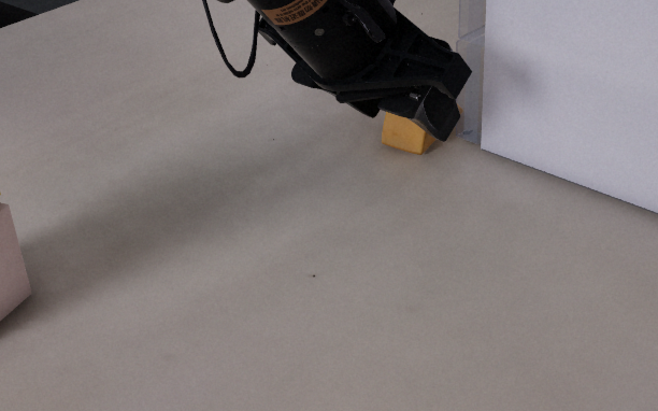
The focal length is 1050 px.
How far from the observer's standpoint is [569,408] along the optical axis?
493mm

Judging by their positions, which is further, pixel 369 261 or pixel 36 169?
pixel 36 169

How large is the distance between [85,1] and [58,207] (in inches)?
14.77

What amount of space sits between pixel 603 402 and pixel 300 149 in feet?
1.002

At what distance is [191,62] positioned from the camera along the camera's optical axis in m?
0.859

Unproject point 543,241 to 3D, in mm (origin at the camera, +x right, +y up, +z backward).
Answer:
(126, -21, -614)

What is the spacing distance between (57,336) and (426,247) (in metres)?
0.215

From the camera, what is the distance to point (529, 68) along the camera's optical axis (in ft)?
2.147

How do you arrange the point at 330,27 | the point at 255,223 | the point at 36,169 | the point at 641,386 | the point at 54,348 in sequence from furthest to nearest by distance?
the point at 36,169 → the point at 255,223 → the point at 330,27 → the point at 54,348 → the point at 641,386

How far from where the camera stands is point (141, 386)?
0.521 m

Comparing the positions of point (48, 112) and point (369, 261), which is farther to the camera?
point (48, 112)

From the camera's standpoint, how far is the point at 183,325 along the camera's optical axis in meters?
0.562

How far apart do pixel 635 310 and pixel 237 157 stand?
0.963ft

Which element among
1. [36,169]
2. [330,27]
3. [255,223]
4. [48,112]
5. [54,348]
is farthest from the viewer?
[48,112]

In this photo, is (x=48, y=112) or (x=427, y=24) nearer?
(x=48, y=112)

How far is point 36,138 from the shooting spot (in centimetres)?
75.8

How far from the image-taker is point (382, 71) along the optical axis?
0.631 metres

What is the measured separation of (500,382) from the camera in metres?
0.511

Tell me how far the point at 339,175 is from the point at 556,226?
0.148 meters

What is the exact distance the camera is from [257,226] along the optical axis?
643mm

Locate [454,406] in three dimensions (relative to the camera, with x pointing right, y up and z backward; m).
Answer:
(0.060, -0.096, -0.498)

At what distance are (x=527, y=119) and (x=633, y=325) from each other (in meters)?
0.177

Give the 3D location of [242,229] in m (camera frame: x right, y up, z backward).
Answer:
(-0.053, -0.015, -0.641)
